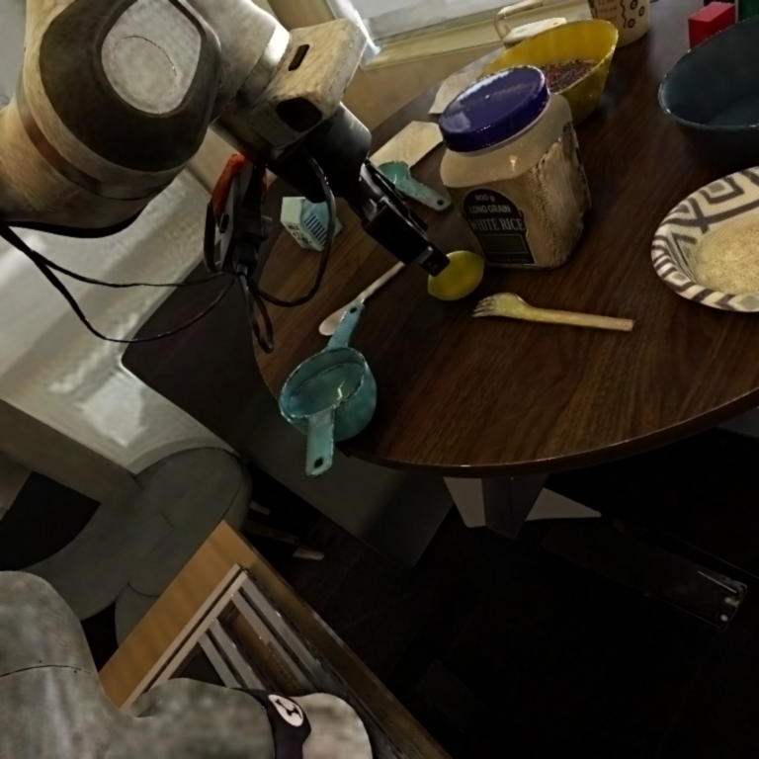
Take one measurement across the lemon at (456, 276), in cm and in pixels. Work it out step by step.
Physical size ≈ 5.6 cm
Endpoints: (437, 297), (476, 255)
Size in pixels = √((476 - 437)² + (297 - 255)²) = 57 px
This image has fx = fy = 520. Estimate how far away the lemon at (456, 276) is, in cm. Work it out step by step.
Distance from the camera = focal length × physical size / size in pixels = 520 × 5.6 / 57 = 51.1 cm
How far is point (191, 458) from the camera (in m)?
1.678
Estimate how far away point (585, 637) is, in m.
1.248
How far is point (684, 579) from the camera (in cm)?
95.8
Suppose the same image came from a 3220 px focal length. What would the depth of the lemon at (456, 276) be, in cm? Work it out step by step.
Distance from the camera = focal length × physical size / size in pixels = 3220 × 5.6 / 57 = 316.4 cm
